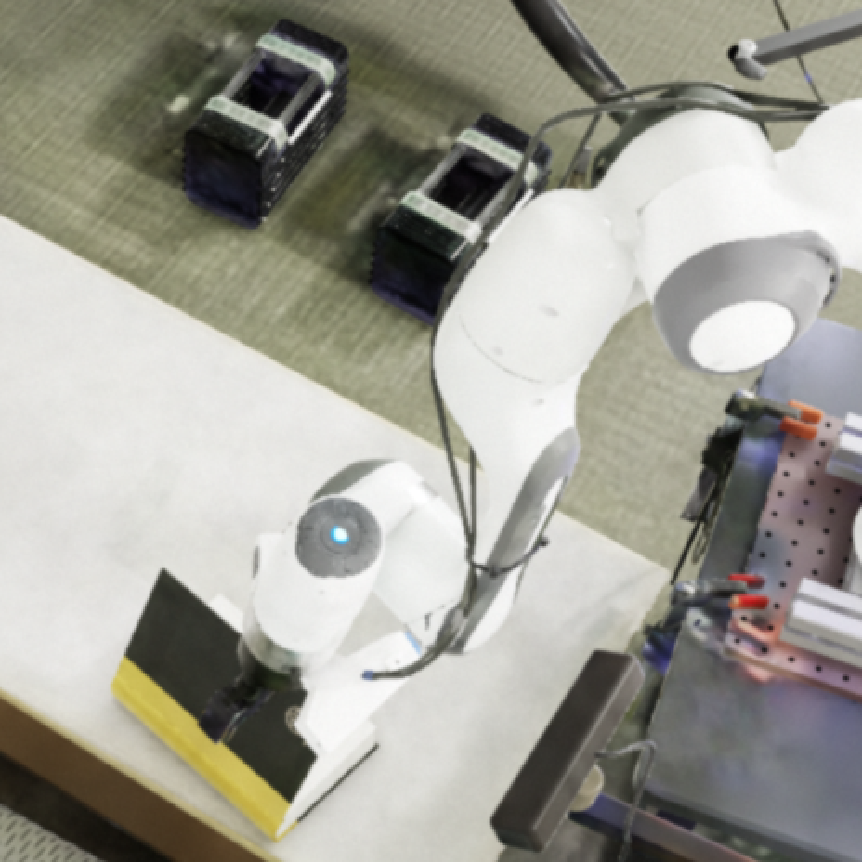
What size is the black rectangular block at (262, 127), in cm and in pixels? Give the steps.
Physical size ≈ 35.2 cm
Edges: (200, 208), (331, 39)
Size in pixels = √((331 − 200)² + (208 − 39)²) = 214 px
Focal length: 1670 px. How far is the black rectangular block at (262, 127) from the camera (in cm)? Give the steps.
Distance = focal length × physical size / size in pixels = 1670 × 35.2 / 214 = 274.7 cm
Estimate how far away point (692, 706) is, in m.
1.51
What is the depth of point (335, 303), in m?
2.69
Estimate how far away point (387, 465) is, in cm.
139.9
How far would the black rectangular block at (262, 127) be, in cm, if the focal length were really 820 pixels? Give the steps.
Distance = focal length × physical size / size in pixels = 820 × 35.2 / 214 = 134.9 cm
